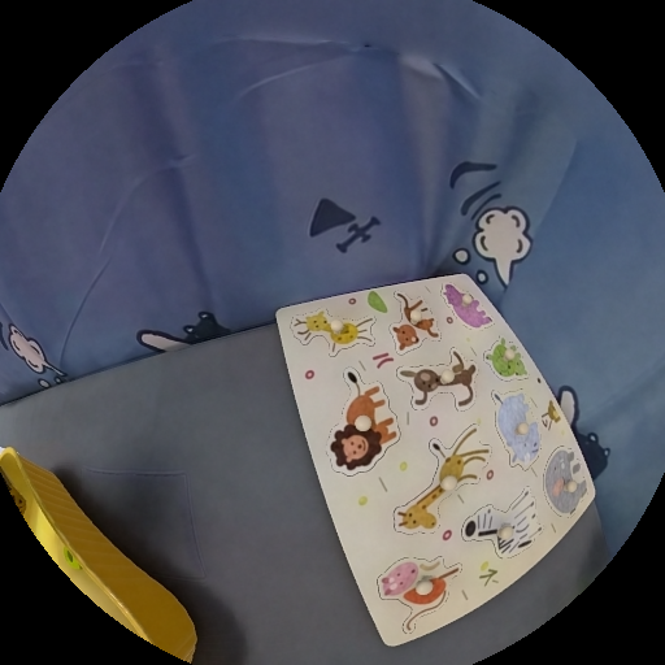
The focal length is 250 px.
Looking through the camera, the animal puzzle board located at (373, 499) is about 0.13 m away.
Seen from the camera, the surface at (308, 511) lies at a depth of 0.13 m.
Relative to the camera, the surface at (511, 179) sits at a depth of 0.16 m.
